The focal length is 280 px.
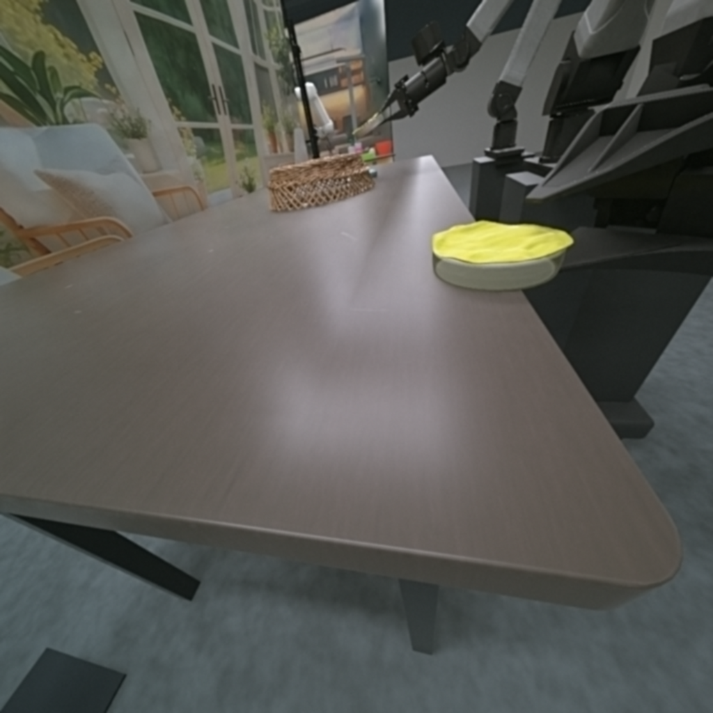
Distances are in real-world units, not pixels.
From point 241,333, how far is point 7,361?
0.636 feet

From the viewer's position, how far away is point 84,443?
0.425 ft

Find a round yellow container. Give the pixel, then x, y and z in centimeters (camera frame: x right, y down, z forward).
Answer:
(456, 262), at (6.8, -6.5, 18.9)

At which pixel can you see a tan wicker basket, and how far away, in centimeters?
(327, 167), 57.9 centimeters

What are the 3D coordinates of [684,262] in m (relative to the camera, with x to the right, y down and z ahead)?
(0.231, -0.066, 0.193)

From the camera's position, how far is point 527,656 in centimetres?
53.6

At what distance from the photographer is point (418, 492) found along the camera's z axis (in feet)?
0.290

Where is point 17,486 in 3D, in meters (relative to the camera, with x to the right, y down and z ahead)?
(-0.142, 0.054, 0.115)

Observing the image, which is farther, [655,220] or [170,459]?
[655,220]

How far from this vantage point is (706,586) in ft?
1.878

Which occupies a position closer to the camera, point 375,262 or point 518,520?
point 518,520

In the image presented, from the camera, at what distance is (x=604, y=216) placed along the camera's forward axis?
0.235 meters

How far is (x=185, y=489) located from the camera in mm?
102

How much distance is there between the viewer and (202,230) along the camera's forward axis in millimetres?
569

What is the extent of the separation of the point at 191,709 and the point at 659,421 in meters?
1.417

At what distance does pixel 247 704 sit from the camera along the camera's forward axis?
1.778 feet

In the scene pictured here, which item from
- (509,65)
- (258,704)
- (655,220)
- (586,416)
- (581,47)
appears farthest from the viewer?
(509,65)

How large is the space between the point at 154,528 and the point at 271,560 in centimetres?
80.0

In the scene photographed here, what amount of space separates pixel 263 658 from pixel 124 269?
2.644ft
